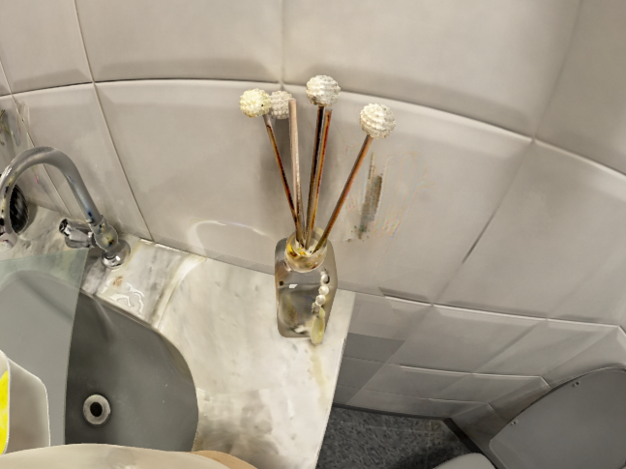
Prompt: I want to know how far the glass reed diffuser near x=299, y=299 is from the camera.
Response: about 10.7 inches

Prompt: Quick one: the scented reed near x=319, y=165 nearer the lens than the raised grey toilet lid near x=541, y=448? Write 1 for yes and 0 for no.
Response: 1

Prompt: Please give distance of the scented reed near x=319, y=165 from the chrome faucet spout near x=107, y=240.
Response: about 12.8 inches

